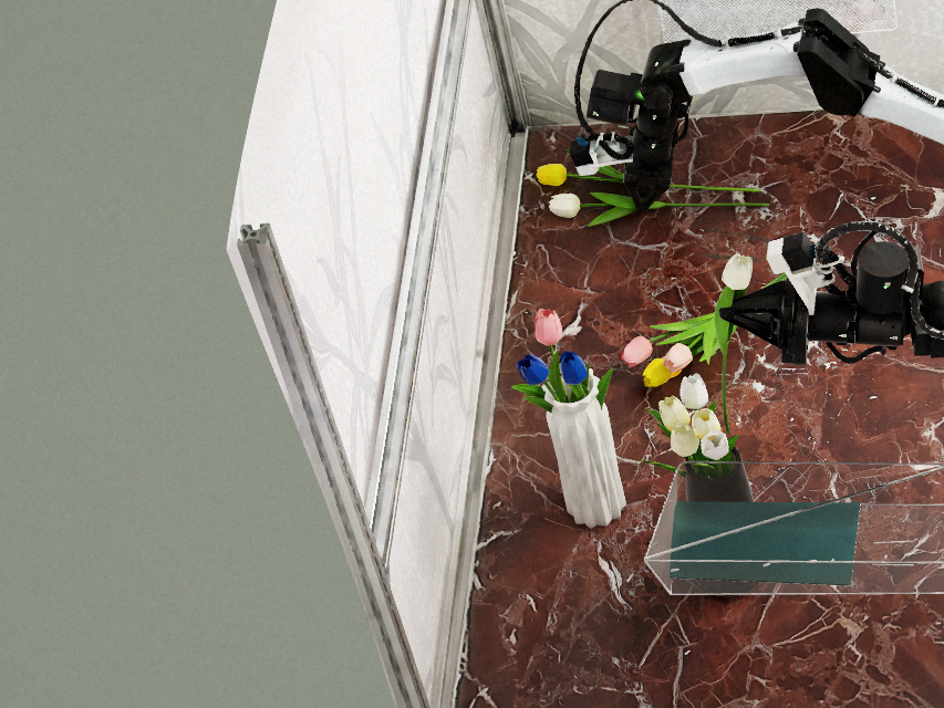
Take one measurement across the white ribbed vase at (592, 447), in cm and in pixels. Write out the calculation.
Actual span ≈ 7.8 cm
Opposite edges: (556, 456), (613, 443)
Span in pixels = √((613 − 556)² + (456 − 443)²) = 58 px
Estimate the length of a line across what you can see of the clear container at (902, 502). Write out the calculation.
Actual span ≈ 15.5 cm
Opposite edges: (801, 462), (801, 594)
Span in pixels = 594 − 462 = 132 px
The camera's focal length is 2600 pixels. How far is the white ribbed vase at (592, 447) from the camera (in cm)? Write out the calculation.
Depth = focal length × actual span ÷ span in pixels = 2600 × 7.8 ÷ 58 = 349.7 cm
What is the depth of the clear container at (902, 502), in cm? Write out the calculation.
Depth = focal length × actual span ÷ span in pixels = 2600 × 15.5 ÷ 132 = 305.3 cm
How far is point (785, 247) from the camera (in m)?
2.904
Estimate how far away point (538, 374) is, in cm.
321.8
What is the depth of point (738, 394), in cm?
355.4
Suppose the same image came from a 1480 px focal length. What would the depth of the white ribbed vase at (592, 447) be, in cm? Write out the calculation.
Depth = focal length × actual span ÷ span in pixels = 1480 × 7.8 ÷ 58 = 199.0 cm
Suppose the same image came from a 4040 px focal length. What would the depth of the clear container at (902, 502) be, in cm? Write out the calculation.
Depth = focal length × actual span ÷ span in pixels = 4040 × 15.5 ÷ 132 = 474.4 cm
